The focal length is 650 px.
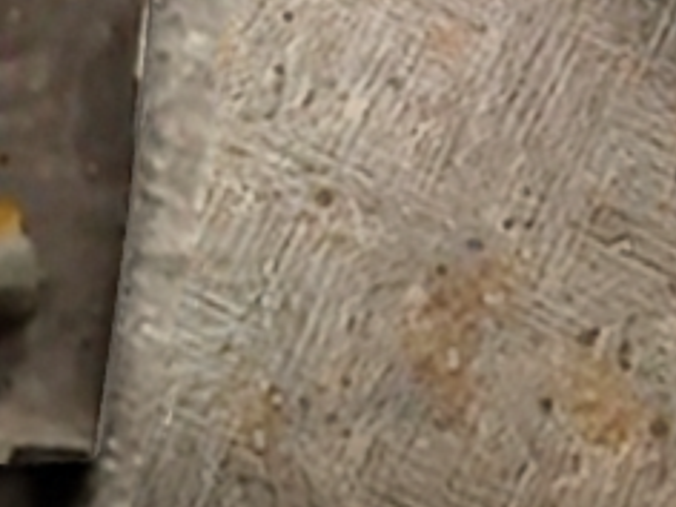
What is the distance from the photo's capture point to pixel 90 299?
0.682ft

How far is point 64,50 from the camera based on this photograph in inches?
8.51

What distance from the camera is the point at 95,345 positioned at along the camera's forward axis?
8.13 inches

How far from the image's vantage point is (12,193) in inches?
8.12

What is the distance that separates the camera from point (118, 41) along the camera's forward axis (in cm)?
22.1

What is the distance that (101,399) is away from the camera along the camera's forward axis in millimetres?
205

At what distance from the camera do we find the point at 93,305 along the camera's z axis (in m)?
0.208
